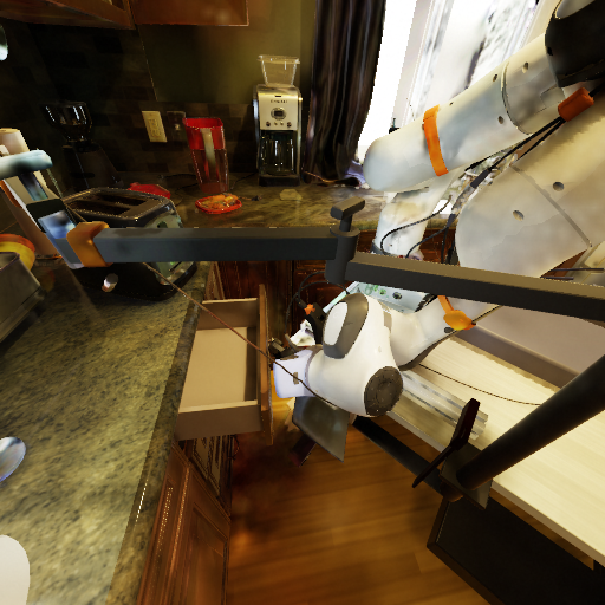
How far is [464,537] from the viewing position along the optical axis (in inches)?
33.67

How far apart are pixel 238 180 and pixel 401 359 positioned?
117.3 centimetres

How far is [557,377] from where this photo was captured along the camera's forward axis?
56.8cm

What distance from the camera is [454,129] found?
0.414m

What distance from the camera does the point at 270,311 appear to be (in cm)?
120.8

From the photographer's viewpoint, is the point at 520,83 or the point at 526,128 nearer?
the point at 520,83

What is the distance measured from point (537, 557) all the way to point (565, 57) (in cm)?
128.3

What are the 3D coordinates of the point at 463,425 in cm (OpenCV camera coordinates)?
(26.8, 20.5, 43.4)

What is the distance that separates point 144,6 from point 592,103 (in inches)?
53.45

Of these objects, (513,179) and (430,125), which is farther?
(430,125)

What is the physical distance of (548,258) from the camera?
247mm

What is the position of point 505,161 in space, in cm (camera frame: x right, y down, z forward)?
(93.8, -65.4, 121.0)

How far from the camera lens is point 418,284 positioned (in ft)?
0.697

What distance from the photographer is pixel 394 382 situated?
348mm

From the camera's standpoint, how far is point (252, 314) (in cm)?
75.9

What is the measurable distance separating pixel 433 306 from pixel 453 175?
0.320 metres

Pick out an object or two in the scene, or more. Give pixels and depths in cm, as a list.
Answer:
- red pitcher (201, 130): 92.9 cm

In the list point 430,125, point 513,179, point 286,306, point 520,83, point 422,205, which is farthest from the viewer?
point 286,306
